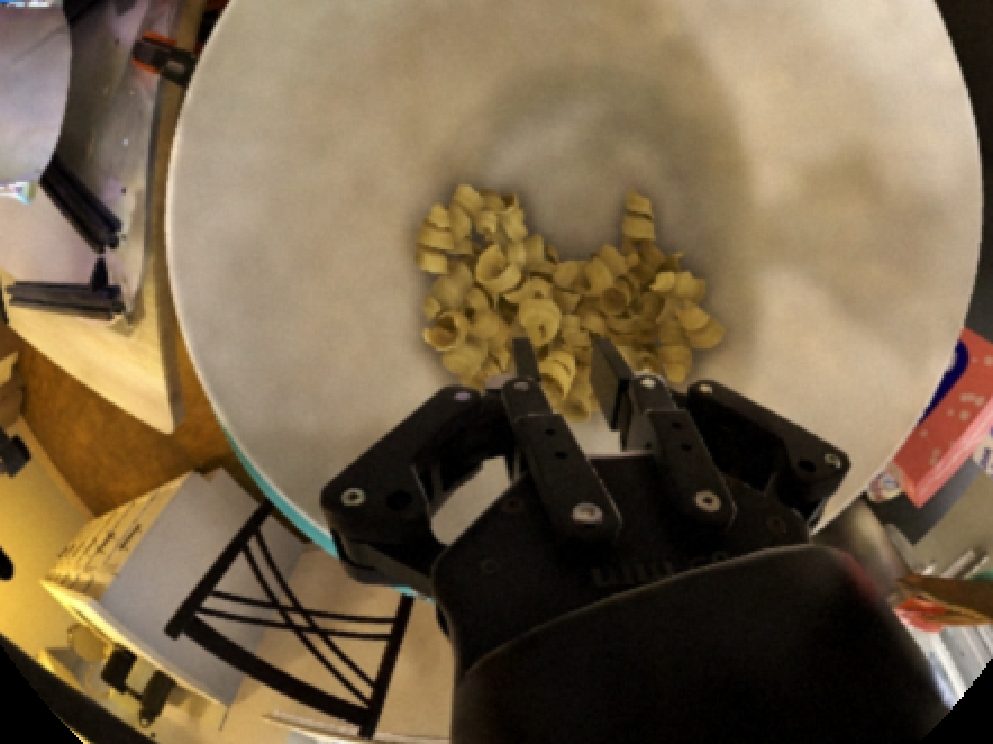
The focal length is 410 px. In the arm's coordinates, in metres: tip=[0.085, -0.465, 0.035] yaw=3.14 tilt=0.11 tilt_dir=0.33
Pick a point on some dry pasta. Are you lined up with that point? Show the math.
Dry pasta: pixel (513, 277)
Spot straight below the gripper: (553, 309)
Gap right in the image ≈ -0.022 m
Gap up in the image ≈ 0.016 m
Image right, in the arm's axes = (cos(yaw), sin(yaw)) = (cos(3.14), sin(3.14)) = (-1.000, 0.002)
Image up, in the arm's axes = (-sin(yaw), cos(yaw)) = (-0.002, -1.000)
Move = gap right × image right + gap up × image up = -0.022 × (-1.000, 0.002) + 0.016 × (-0.002, -1.000) = (0.022, -0.016) m
Goal = tip + move = (0.085, -0.465) + (0.022, -0.016) = (0.107, -0.481) m
Length of the move = √(0.022² + (-0.016)²) = 0.027 m
Lined up (within 0.02 m)? 0.027 ≥ 0.02, so no
